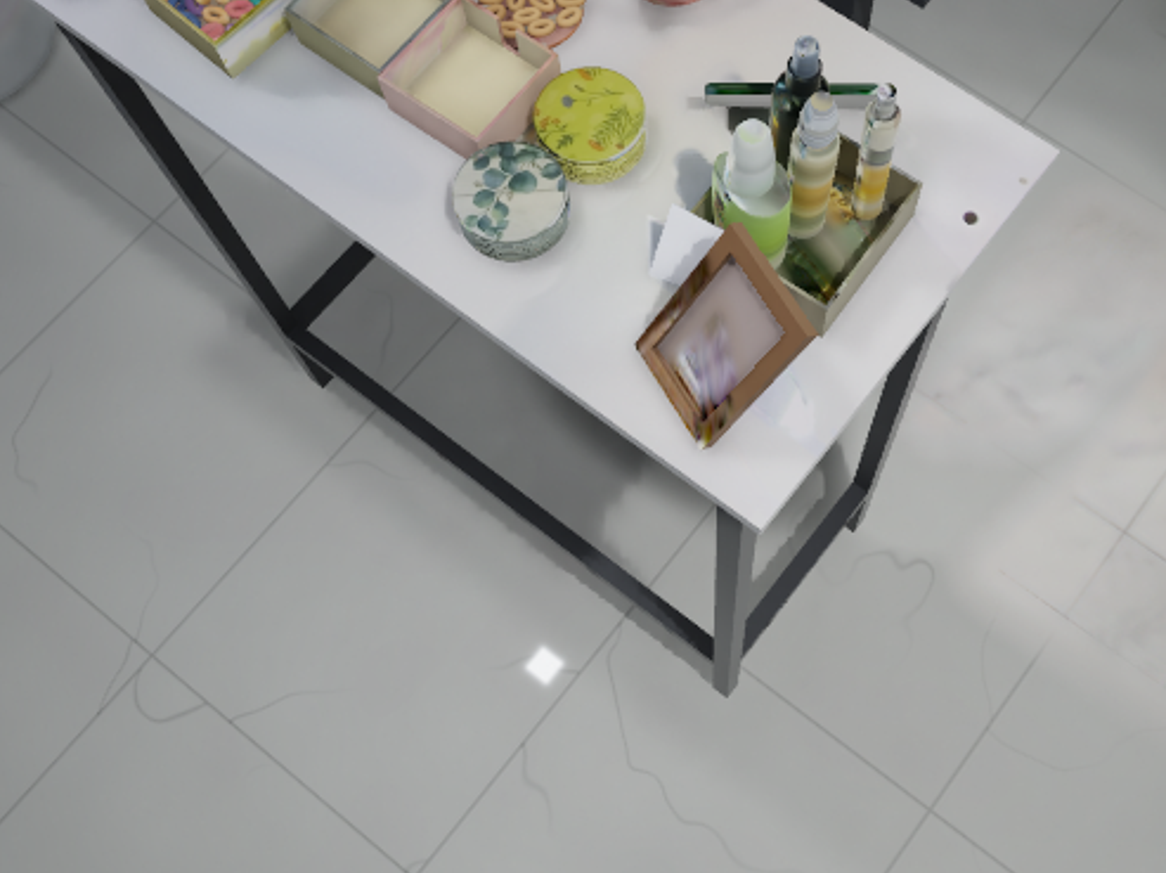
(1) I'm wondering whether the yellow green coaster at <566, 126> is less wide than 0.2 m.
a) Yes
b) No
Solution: a
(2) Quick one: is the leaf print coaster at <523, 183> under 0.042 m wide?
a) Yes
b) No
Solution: b
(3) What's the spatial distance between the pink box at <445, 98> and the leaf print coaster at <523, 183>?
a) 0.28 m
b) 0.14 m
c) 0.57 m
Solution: b
